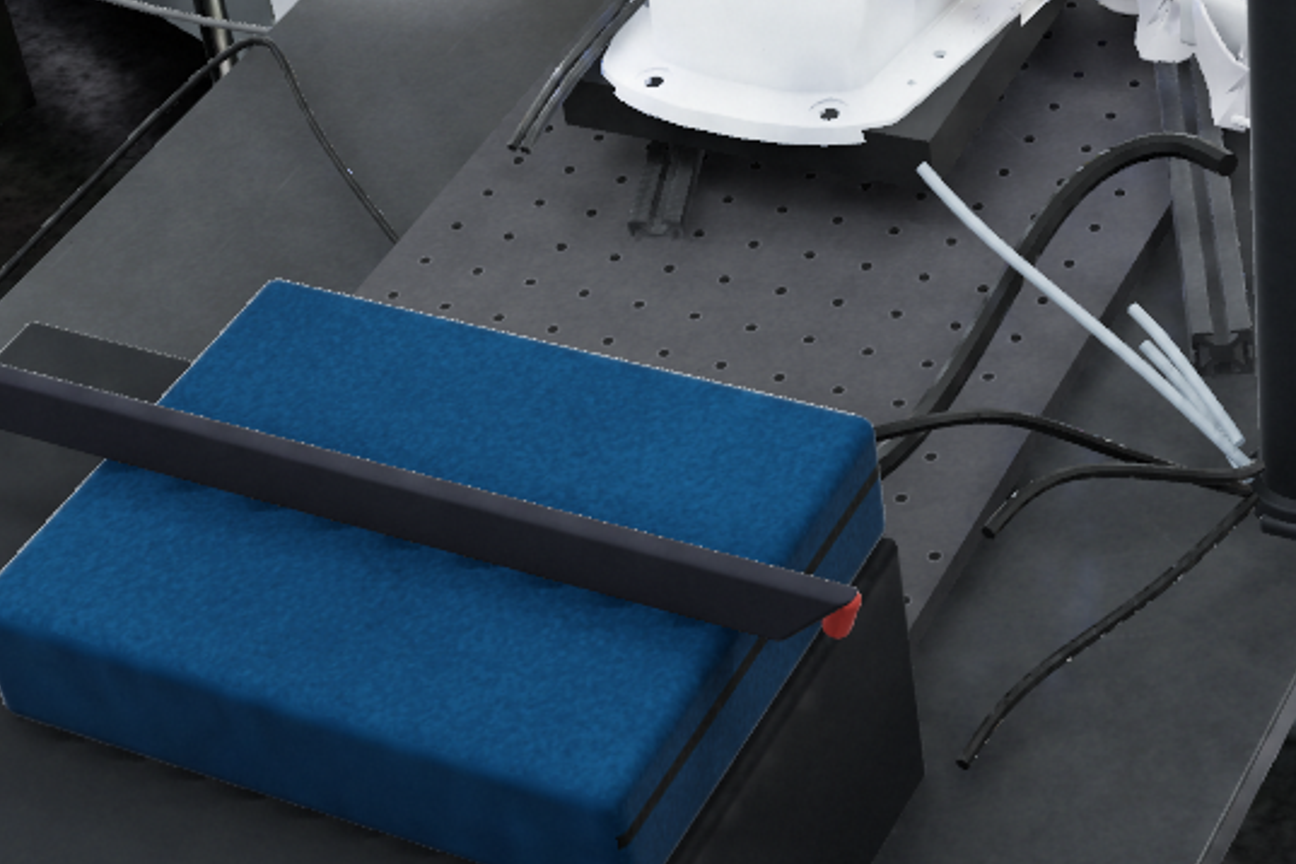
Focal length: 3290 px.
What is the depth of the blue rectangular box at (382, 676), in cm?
100.1
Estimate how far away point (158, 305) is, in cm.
140.4
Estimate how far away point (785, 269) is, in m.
1.339
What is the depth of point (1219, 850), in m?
1.091
